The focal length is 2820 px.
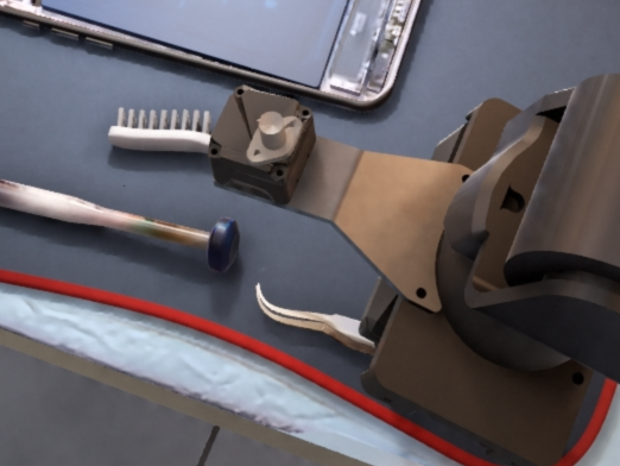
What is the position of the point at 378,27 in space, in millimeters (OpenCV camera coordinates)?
(24, -73, 1007)

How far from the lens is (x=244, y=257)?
0.979m

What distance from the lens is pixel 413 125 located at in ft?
3.270

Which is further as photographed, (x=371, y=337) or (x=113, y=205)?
(x=113, y=205)

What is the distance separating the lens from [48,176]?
994 millimetres

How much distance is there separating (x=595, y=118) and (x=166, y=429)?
965mm

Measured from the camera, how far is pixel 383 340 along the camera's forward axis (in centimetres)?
84.8

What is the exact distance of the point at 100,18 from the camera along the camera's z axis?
39.88 inches

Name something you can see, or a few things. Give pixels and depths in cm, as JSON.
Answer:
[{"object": "steel tweezers", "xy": [341, 329], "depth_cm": 95.9}, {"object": "blue capped screwdriver", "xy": [225, 240], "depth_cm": 96.2}, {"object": "opened phone", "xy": [298, 21], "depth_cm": 100.9}, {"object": "white toothbrush", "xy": [171, 136], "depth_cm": 98.6}]

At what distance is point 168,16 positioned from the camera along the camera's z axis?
1012 mm

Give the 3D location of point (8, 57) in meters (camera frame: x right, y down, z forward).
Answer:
(-0.108, -0.063, 1.014)

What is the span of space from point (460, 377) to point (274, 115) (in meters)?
0.099

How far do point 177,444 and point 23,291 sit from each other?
742 millimetres

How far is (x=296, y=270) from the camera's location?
976 millimetres

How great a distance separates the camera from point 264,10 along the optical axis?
39.83 inches

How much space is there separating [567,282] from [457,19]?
26.3 cm
